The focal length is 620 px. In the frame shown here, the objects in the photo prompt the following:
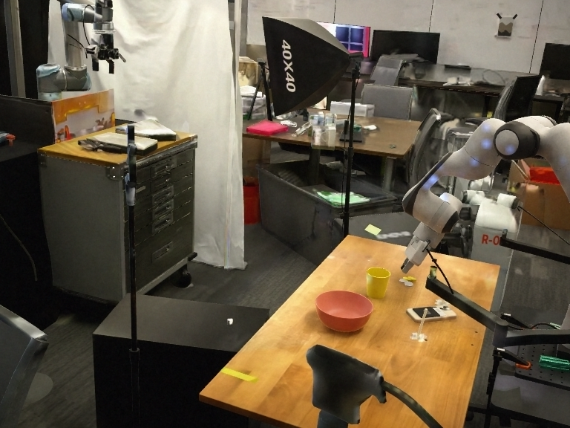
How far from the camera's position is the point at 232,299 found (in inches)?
139.17

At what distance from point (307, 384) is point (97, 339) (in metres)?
0.951

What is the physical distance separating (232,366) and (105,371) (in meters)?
0.816

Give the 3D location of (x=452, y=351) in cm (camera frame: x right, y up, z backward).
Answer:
(46.7, -38.4, -174.2)

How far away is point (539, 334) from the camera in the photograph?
1.283m

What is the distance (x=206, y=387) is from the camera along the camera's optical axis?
4.981 feet

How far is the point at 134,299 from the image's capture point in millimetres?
1626

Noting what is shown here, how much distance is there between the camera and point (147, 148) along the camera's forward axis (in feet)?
9.543

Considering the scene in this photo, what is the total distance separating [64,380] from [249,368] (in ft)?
4.839

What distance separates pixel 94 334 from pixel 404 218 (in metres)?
2.158

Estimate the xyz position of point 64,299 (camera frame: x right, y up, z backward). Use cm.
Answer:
(-115.6, -44.9, -327.0)

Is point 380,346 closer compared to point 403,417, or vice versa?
point 403,417

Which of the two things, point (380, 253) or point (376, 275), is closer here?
point (376, 275)

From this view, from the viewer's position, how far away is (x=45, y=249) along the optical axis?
10.008 ft

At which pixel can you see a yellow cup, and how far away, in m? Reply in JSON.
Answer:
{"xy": [381, 281], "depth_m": 1.980}

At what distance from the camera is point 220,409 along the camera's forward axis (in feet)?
7.281

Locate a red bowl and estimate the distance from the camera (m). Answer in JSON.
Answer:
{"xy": [340, 315], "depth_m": 1.891}

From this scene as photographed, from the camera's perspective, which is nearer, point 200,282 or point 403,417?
point 403,417

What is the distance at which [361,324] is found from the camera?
1.783m
